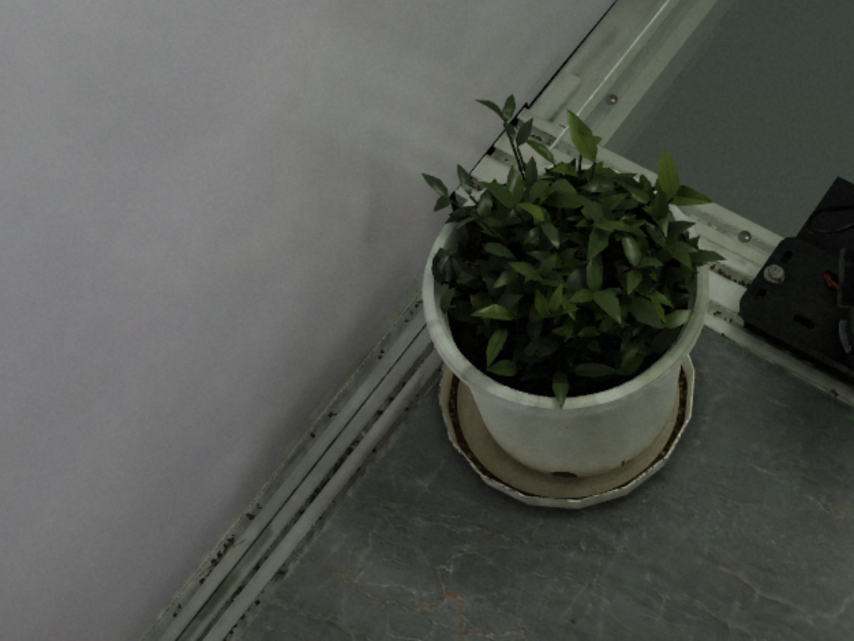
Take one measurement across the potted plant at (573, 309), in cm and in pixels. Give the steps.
Real span ≈ 16.7 cm
Endpoints: (424, 270), (695, 341)
Span in the image = √((695 - 424)² + (341 - 270)²) = 280 px
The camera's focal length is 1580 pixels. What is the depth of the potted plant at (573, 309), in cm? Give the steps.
Depth = focal length · real span / span in the image = 1580 · 16.7 / 280 = 94.2 cm
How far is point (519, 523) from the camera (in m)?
1.016
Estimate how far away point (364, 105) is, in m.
0.966
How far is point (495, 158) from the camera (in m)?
1.154
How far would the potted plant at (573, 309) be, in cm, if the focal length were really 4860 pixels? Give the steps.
Depth = focal length · real span / span in the image = 4860 · 16.7 / 280 = 289.9 cm
